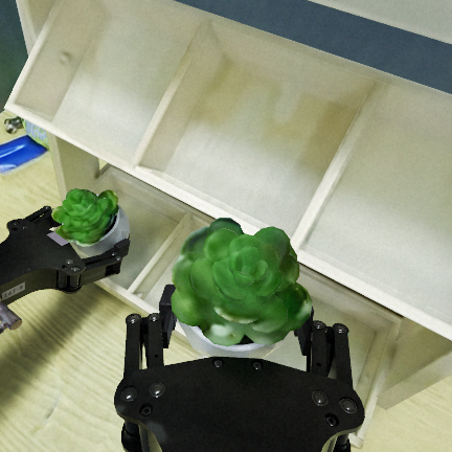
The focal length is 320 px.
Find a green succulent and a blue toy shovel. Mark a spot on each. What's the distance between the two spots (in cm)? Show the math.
Green succulent: at (88, 212), depth ≈ 29.3 cm
Blue toy shovel: at (17, 160), depth ≈ 49.6 cm
Offset in the image plane ≈ 21.1 cm
Depth offset = 49.6 - 29.3 = 20.3 cm
Straight-line distance = √(offset in the image plane² + depth offset²) = √(21.1² + 20.3²) = 29.3 cm
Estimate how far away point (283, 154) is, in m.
0.256
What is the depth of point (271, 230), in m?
0.146
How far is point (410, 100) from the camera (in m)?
0.206
